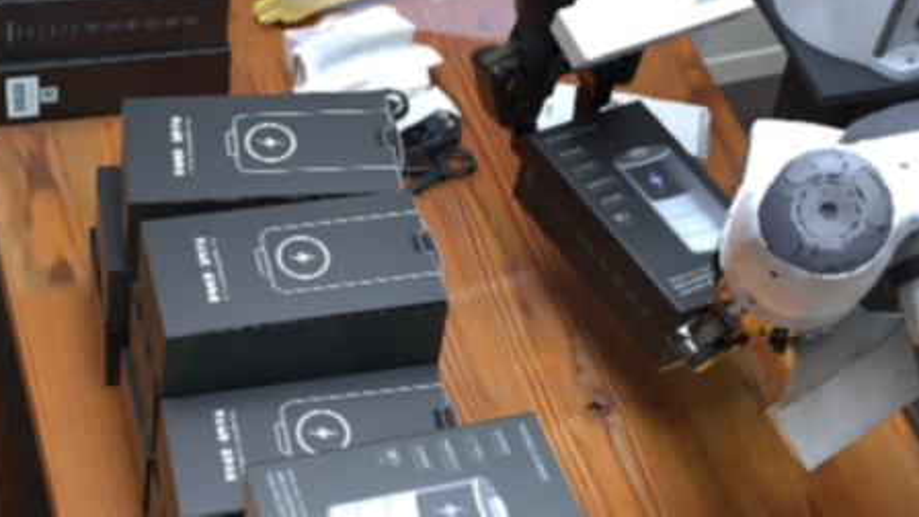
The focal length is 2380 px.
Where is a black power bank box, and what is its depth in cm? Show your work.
Position in the image: (641, 189)
Edge pixels: (578, 272), (702, 168)
Apparent span = √((702 − 578)² + (272 − 168)²) = 162 px
Real span ≈ 11.5 cm
Distance = focal length × real span ÷ apparent span = 2380 × 11.5 ÷ 162 = 169.0 cm
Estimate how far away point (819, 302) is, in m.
1.291
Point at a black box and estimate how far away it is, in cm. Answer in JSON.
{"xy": [200, 27], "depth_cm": 182.4}
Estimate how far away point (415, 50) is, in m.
1.917
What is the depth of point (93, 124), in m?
1.854
